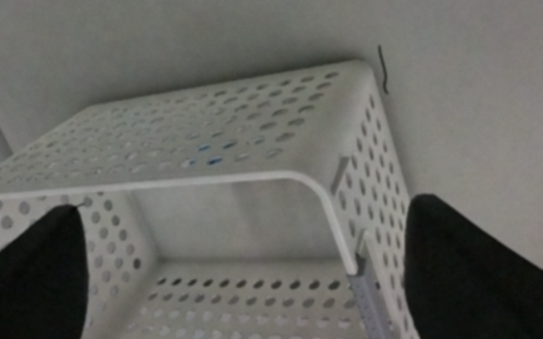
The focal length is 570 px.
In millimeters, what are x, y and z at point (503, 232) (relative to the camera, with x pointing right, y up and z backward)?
(147, -38, -380)

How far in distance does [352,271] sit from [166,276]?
0.913ft

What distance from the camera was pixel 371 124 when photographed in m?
0.32

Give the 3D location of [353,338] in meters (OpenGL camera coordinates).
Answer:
(0.051, -0.103, -0.380)

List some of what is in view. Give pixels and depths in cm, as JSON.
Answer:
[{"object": "white basket", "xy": [295, 171], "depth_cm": 23.0}]

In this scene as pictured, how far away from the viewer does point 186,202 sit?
0.47m

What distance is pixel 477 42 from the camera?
1.033 ft

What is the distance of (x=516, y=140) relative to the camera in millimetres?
340

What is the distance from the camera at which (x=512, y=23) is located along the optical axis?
30.2 centimetres

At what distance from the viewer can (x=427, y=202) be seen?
0.366 feet

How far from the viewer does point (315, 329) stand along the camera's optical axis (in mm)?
397

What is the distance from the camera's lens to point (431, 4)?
311 millimetres
